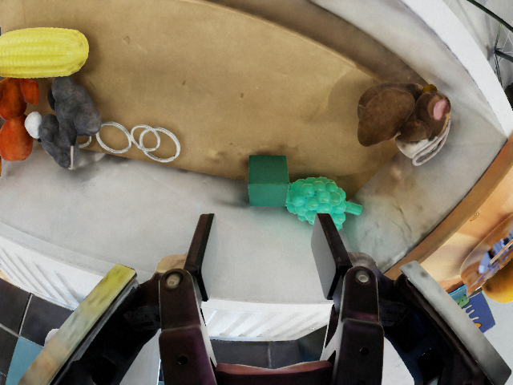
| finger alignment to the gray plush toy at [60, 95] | 4.9 inches to the left, 3.0 inches up |
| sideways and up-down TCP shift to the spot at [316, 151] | 1.7 inches to the right, 0.5 inches up |
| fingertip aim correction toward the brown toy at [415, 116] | 3.3 inches to the right, 2.3 inches up |
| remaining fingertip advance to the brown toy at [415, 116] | 0.6 inches |
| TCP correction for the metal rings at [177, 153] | 2.5 inches to the left, 0.6 inches up |
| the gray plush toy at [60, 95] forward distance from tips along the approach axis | 0.8 inches |
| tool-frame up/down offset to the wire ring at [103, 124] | 1.8 inches up |
